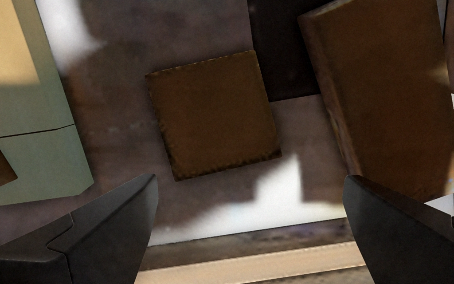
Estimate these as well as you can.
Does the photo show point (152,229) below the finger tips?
Yes
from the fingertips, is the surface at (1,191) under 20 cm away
Yes
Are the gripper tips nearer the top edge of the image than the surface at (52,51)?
No
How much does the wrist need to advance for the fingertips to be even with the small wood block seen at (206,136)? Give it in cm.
2.5 cm
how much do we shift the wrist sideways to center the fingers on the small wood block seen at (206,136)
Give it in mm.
Left: 17 mm
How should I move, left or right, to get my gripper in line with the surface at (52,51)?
Left
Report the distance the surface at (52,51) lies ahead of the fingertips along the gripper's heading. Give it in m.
0.040 m
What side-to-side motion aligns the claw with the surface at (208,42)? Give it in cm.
Left: 1.6 cm
